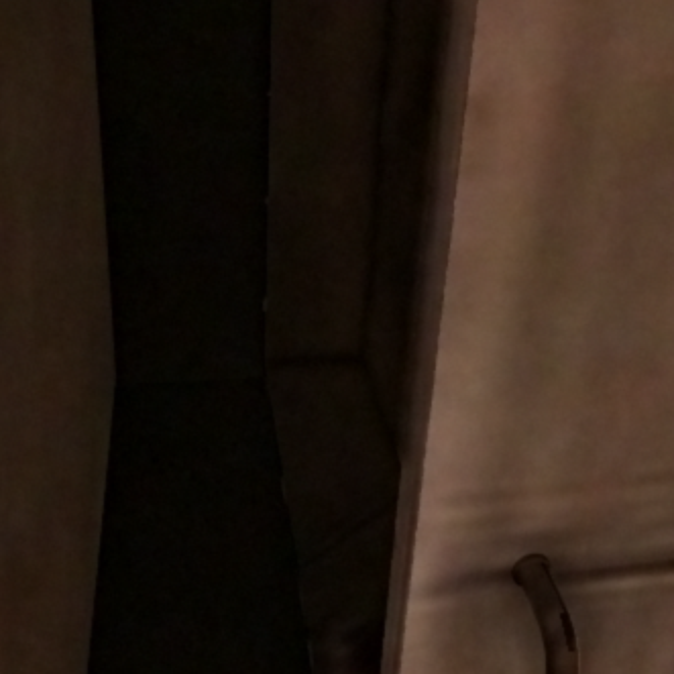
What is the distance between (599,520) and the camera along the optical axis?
0.768 feet

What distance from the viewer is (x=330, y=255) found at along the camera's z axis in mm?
859

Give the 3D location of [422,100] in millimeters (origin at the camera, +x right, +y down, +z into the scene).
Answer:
(62, -171, 660)

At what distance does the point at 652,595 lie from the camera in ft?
0.827

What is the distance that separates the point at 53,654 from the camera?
1.528 feet

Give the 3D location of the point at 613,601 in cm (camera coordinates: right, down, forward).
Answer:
(7.7, 7.3, 25.1)

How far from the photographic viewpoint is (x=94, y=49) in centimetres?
75.3

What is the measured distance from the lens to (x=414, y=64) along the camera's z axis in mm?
680

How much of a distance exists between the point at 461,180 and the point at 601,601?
13.4 centimetres

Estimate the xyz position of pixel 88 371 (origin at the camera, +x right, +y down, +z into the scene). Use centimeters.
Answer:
(-16.5, 2.2, 65.4)

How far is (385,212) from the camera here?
0.796m

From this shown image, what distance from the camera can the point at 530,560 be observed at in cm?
23.4

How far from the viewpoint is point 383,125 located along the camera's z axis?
79.2 centimetres

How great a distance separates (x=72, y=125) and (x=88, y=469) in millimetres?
223

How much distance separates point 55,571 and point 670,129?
391 millimetres
